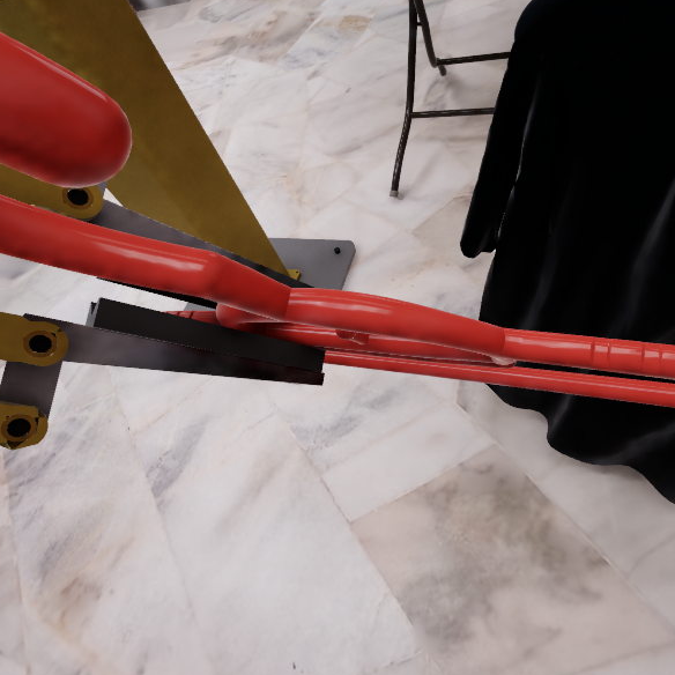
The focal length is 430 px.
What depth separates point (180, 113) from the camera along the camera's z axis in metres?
0.79

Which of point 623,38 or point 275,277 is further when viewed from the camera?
point 623,38

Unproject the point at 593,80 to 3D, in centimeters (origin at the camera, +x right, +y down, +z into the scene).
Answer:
(18.3, -18.3, 30.1)

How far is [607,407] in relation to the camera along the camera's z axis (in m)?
0.56

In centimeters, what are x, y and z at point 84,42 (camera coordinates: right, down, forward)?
(-33.9, -39.9, 62.6)

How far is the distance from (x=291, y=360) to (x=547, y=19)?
32.2 centimetres

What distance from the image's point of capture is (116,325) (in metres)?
0.11

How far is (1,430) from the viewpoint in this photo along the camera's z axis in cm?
9.6

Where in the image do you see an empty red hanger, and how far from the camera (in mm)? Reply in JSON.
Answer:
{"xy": [453, 349], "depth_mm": 113}

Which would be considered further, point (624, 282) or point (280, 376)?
point (624, 282)

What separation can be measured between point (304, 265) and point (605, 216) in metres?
0.91

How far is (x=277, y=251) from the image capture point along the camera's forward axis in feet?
4.19

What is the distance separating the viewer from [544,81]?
0.32 metres

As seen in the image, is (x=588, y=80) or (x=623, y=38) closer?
(x=623, y=38)

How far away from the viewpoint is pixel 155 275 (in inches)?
3.05

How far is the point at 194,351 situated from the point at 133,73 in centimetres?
75.2

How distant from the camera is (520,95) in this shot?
35.0 centimetres

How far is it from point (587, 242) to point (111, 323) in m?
0.42
